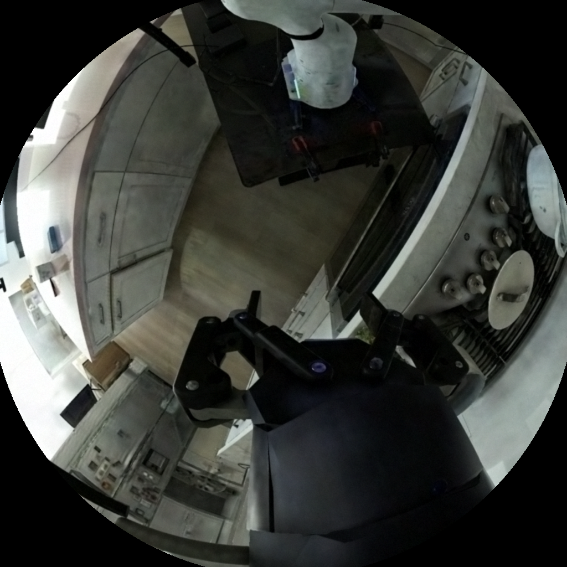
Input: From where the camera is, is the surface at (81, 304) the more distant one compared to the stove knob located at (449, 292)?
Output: yes
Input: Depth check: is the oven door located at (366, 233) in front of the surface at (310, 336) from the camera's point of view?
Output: yes
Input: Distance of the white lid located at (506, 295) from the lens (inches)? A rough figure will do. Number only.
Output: 10
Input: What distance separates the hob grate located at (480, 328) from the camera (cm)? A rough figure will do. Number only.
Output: 31
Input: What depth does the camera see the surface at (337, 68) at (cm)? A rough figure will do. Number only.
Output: 21
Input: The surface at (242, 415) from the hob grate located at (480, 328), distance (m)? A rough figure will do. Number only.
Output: 0.54
